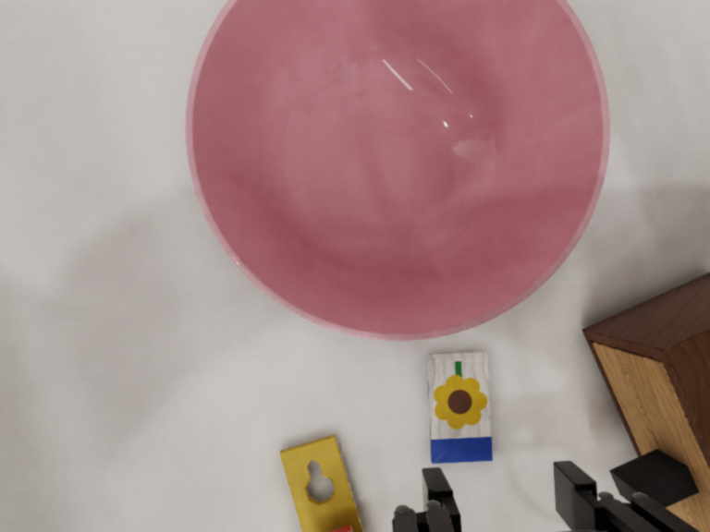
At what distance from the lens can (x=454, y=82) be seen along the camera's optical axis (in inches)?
9.10

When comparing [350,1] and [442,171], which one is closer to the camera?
[350,1]

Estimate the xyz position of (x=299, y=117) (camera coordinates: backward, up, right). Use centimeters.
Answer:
(-23.2, 7.0, -2.6)

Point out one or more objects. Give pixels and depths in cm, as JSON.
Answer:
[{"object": "yellow bar", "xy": [293, 459], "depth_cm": 24.1}, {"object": "pink bowl", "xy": [458, 201], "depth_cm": 23.7}, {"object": "sunflower card", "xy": [470, 395], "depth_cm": 24.4}]

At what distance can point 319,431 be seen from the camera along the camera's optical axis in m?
0.246

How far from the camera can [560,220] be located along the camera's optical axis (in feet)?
0.616

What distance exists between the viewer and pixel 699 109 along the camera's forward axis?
0.823 ft

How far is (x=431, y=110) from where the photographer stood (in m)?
0.238

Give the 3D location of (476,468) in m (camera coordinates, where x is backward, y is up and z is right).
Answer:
(-0.247, -0.101, 0.061)

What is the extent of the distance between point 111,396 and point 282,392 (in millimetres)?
84

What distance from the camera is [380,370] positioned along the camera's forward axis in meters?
0.247

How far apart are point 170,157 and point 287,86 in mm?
71

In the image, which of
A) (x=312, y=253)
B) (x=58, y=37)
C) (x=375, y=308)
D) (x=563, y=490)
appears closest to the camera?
(x=563, y=490)

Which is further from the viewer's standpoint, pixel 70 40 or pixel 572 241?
pixel 70 40

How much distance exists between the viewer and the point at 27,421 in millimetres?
244

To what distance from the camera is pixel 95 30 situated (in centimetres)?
24.6

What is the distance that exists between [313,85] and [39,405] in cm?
20.5

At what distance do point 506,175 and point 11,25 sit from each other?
25.2 cm
